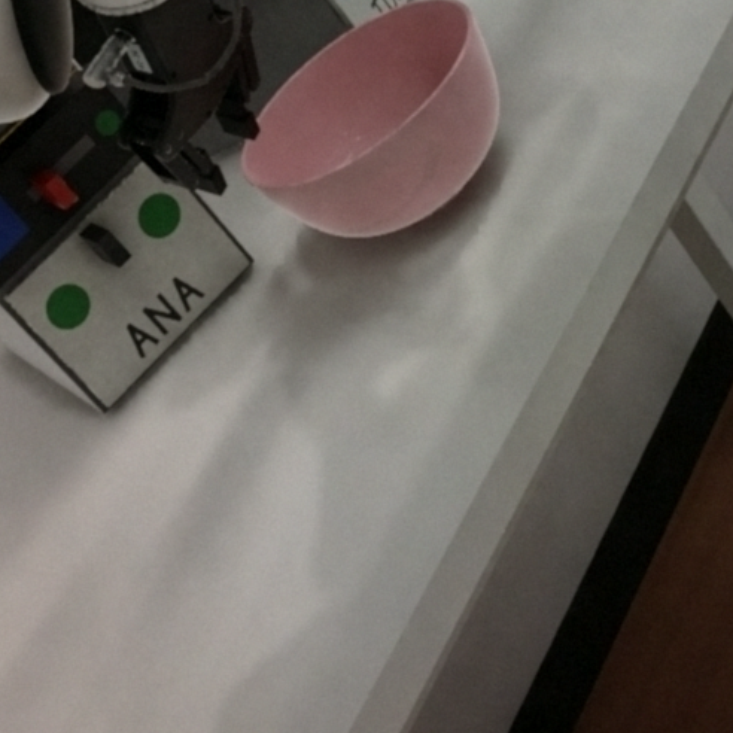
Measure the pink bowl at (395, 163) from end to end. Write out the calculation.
Real span ≈ 13.5 cm
Endpoints: (282, 208), (485, 46)
Apparent span = sqrt((485 - 282)^2 + (208 - 46)^2) = 260 px
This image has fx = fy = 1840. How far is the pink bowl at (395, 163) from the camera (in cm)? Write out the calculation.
Distance = focal length * real span / apparent span = 1840 * 13.5 / 260 = 95.5 cm
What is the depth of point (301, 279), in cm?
102.3
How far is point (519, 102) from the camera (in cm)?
102.4
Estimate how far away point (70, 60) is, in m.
0.526
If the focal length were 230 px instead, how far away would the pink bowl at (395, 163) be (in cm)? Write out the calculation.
Distance = focal length * real span / apparent span = 230 * 13.5 / 260 = 11.9 cm
